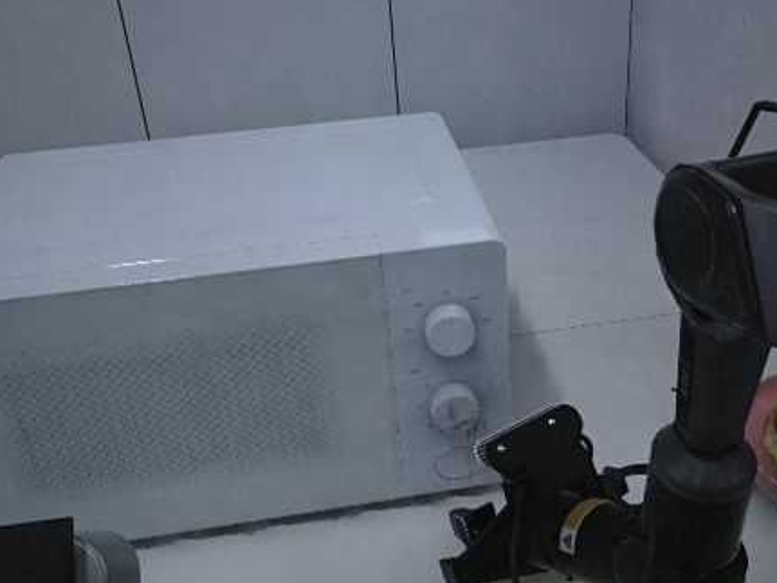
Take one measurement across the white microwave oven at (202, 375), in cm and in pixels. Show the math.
Physical size ≈ 37.4 cm
Edge pixels: (179, 137), (218, 526)
Size in pixels = √((218 − 179)² + (526 − 137)²) = 391 px
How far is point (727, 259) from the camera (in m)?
0.349
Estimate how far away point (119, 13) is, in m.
1.386
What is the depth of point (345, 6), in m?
1.436
